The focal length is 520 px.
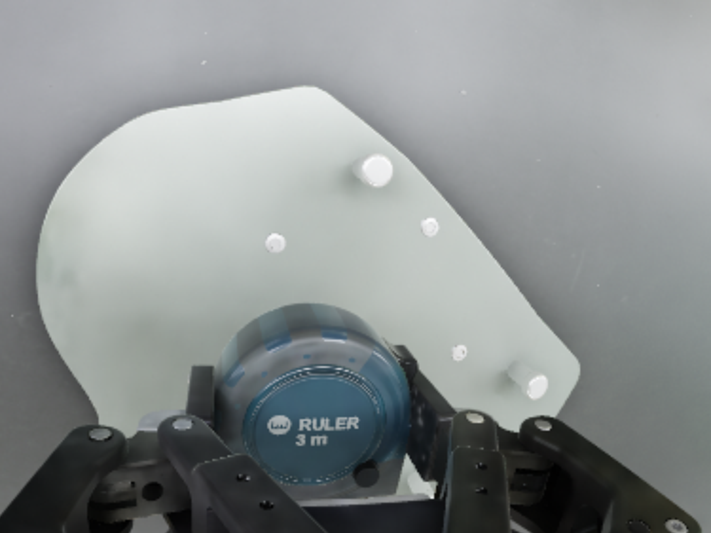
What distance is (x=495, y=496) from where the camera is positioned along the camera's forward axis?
0.292ft

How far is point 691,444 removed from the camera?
0.363 metres

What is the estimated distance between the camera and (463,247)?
0.778 ft

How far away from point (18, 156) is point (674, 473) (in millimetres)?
506

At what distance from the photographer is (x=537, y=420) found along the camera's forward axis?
0.428 ft

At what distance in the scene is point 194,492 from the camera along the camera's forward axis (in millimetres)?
90

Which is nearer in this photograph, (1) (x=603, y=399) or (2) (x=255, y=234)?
(2) (x=255, y=234)

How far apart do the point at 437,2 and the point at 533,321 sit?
0.161 meters

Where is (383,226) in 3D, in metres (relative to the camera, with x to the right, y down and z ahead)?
(0.012, -0.017, 0.224)

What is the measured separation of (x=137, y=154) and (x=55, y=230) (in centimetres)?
4.6

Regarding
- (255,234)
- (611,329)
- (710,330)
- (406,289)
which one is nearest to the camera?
(255,234)

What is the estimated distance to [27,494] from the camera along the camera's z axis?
7.4cm

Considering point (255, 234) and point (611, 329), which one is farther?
point (611, 329)

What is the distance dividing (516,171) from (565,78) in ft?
0.203

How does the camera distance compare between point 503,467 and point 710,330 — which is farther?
point 710,330

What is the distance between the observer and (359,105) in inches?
9.06

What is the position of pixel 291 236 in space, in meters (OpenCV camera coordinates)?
(-0.026, -0.013, 0.213)

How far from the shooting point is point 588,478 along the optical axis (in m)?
0.107

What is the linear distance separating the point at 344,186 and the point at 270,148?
1.35 inches

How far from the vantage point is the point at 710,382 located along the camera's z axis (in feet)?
1.152

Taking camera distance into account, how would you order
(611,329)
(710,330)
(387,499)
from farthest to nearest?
(710,330) > (611,329) > (387,499)

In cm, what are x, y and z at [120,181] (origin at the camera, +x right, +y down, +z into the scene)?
(-9.1, -3.5, 18.9)
